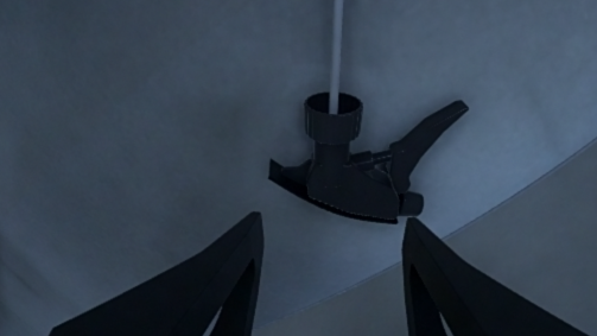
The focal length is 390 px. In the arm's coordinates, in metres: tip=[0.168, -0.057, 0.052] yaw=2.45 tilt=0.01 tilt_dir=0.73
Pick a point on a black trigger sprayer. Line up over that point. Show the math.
Black trigger sprayer: at (367, 196)
Going straight down, the gripper lands at: (337, 131)
Gap right in the picture ≈ 0.017 m
Gap up in the picture ≈ -0.043 m
Picture right, in the arm's axes = (cos(yaw), sin(yaw)) = (cos(2.45), sin(2.45)) = (-0.770, 0.638)
Picture up, in the arm's axes = (-sin(yaw), cos(yaw)) = (-0.638, -0.770)
Move = gap right × picture right + gap up × picture up = 0.017 × (-0.770, 0.638) + (-0.043) × (-0.638, -0.770) = (0.014, 0.044) m
Target = tip + move = (0.168, -0.057) + (0.014, 0.044) = (0.182, -0.013) m
Distance to move = √(0.014² + 0.044²) = 0.046 m
Lined up before the move (within 0.02 m)? 0.046 ≥ 0.02, so no
